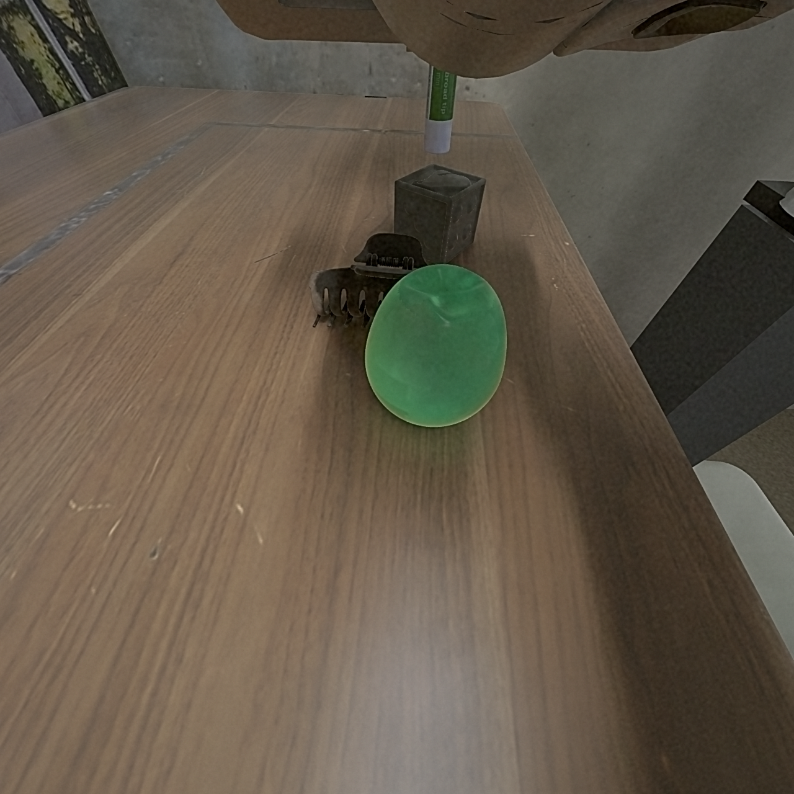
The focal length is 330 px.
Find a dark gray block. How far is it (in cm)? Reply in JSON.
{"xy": [421, 195], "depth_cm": 25.7}
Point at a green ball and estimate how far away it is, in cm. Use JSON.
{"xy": [458, 352], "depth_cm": 13.1}
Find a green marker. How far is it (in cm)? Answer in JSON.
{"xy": [438, 82], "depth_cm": 19.9}
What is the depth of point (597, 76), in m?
0.627
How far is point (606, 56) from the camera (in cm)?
60.6
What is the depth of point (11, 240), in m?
0.295
